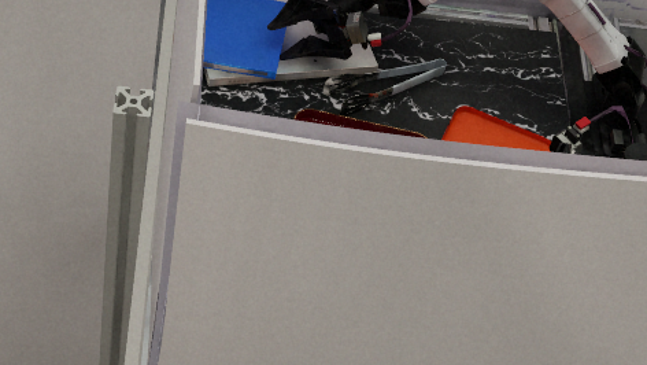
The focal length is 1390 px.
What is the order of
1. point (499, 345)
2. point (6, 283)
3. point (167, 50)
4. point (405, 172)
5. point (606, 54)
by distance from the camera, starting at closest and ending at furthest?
point (167, 50) < point (405, 172) < point (499, 345) < point (606, 54) < point (6, 283)

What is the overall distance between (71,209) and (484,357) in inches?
77.15

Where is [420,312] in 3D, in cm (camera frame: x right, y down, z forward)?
(8.9, 11.9, 127.8)

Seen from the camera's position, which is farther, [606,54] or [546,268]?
[606,54]

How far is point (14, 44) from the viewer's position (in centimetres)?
343.9

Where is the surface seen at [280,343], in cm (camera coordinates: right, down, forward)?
(-4.1, 15.5, 133.6)

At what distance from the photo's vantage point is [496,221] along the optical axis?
46.20 inches

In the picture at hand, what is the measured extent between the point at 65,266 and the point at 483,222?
2004mm

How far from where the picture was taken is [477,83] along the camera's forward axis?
2.521 meters

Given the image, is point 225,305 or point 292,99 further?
point 292,99

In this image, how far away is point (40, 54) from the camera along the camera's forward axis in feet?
11.262

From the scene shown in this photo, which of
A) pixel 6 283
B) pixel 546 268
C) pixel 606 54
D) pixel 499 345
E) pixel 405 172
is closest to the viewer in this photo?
pixel 405 172

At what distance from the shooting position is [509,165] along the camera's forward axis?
1.125m

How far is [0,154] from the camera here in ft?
10.551

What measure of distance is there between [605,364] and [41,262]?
75.67 inches

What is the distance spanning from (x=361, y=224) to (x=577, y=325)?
0.247 metres

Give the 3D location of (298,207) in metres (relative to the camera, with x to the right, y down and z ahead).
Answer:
(-0.021, 0.021, 1.176)

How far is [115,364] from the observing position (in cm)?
141.4

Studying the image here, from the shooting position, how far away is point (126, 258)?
126.2cm

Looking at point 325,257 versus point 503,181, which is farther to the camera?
point 325,257

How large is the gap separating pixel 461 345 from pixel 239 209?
273mm

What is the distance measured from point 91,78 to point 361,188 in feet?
7.710

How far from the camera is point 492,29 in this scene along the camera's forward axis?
2.616m
